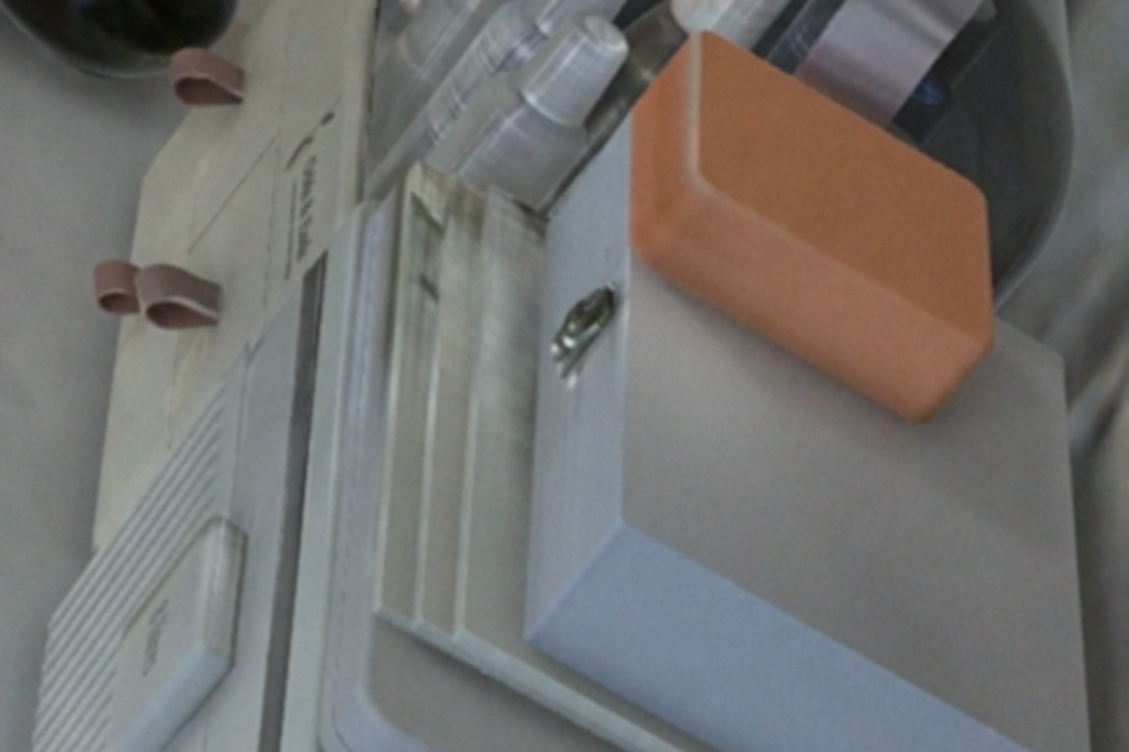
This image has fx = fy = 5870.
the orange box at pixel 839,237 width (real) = 0.1 m.
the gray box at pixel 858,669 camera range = 1.4 m.
